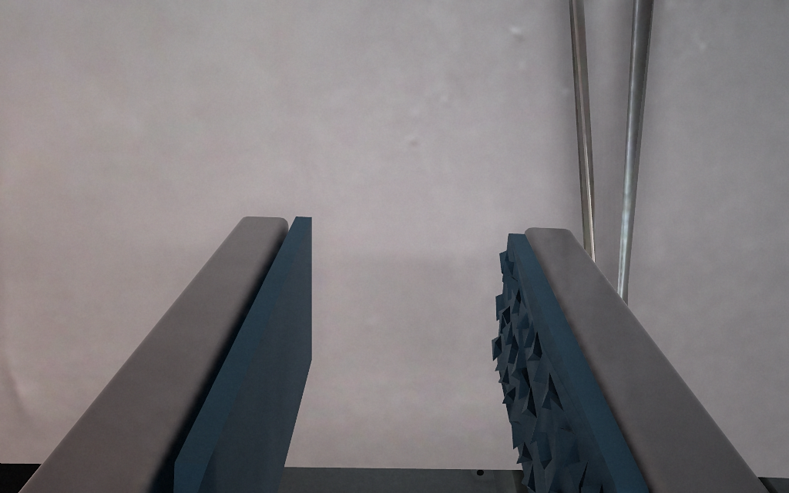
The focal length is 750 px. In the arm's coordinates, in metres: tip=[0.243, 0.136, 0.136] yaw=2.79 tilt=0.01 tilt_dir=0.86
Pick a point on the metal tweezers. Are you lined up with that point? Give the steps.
Metal tweezers: at (639, 29)
Going straight down, the gripper lands at: (404, 202)
Offset right in the image ≈ 0.037 m
Offset up in the image ≈ 0.033 m
Image right, in the arm's axes = (cos(yaw), sin(yaw)) = (cos(2.79), sin(2.79)) = (-0.939, 0.344)
Image up, in the arm's axes = (-sin(yaw), cos(yaw)) = (-0.344, -0.939)
Move = offset right × image right + offset up × image up = 0.037 × (-0.939, 0.344) + 0.033 × (-0.344, -0.939) = (-0.046, -0.018) m
Goal = tip + move = (0.243, 0.136) + (-0.046, -0.018) = (0.197, 0.118) m
Length of the move = √((-0.046)² + (-0.018)²) = 0.049 m
Lined up (within 0.02 m)? 0.049 ≥ 0.02, so no
